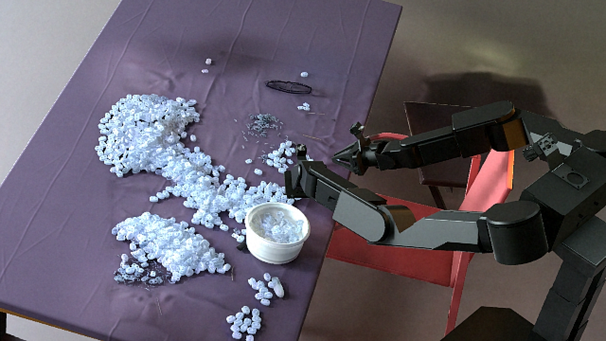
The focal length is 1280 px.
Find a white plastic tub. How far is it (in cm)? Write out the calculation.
Position in the image: (264, 250)
Endpoints: (246, 233), (309, 233)
Size in pixels = 309 − 246 = 63 px
Real size ≈ 16.2 cm
Distance = focal length × real size / size in pixels = 1280 × 16.2 / 63 = 329.1 cm
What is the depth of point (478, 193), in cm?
365.6
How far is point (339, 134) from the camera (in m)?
3.708
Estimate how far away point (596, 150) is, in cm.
303.5
